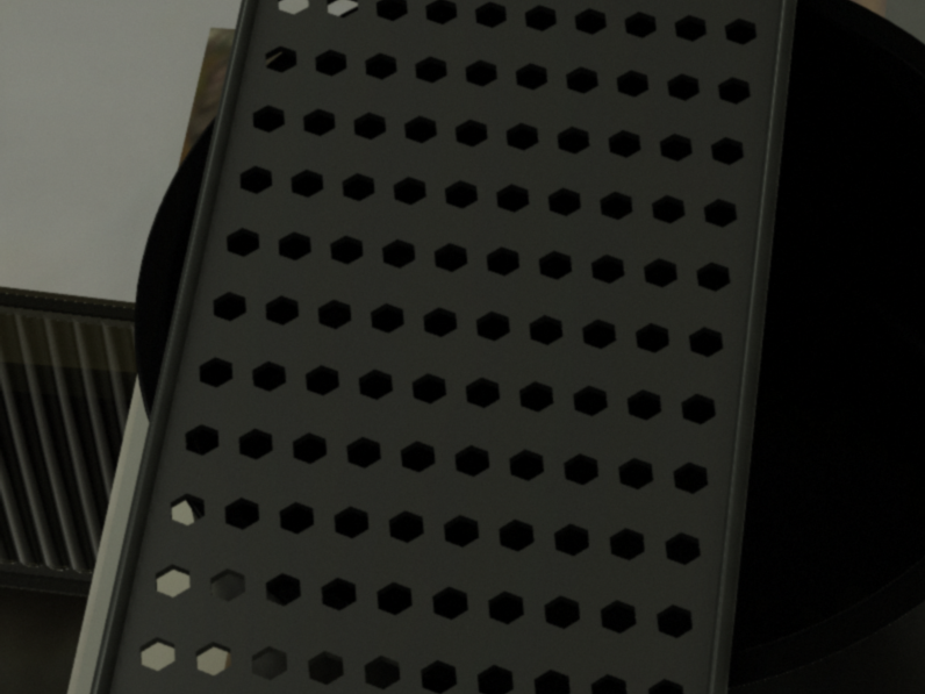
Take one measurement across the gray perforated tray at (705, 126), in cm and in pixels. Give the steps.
Real span ~ 15.8 cm
Edges: (170, 322), (758, 382)
Span in pixels = sqrt((758 - 170)**2 + (382 - 322)**2) = 591 px
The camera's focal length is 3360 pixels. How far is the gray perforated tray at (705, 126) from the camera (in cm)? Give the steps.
Distance = focal length * real span / span in pixels = 3360 * 15.8 / 591 = 89.8 cm
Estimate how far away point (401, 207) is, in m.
0.92
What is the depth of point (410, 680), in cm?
83.6
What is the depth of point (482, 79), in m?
1.00
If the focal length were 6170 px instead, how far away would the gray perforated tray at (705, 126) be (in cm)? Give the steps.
Distance = focal length * real span / span in pixels = 6170 * 15.8 / 591 = 165.0 cm
